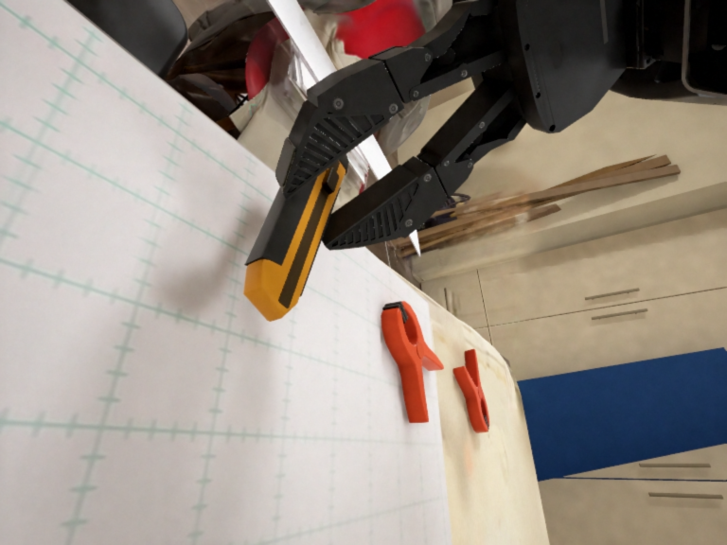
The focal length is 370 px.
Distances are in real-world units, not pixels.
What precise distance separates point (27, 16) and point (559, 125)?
0.25m

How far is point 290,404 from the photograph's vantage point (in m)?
0.22

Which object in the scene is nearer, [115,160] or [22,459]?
[22,459]

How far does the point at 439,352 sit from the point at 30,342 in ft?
1.44

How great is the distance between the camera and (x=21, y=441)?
117mm

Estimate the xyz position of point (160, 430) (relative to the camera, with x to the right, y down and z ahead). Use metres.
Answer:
(-0.085, 0.066, 0.154)

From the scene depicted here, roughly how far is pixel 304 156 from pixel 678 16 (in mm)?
178

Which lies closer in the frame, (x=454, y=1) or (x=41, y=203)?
(x=41, y=203)

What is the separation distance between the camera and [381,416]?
31.1cm

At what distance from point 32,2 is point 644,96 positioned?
35.2cm

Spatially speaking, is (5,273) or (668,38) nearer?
(5,273)

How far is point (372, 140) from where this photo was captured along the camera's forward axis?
103.5cm

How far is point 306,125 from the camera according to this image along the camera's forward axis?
17.3 cm

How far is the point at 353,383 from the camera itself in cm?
28.5

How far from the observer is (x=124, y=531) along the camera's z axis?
135 millimetres

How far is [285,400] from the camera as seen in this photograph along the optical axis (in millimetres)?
219

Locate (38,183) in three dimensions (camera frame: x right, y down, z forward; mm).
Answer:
(-122, -34, 139)

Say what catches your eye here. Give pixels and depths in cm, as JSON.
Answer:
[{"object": "long white board", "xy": [291, 21], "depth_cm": 73.6}, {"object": "orange spring clamp", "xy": [400, 333], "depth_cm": 33.9}]
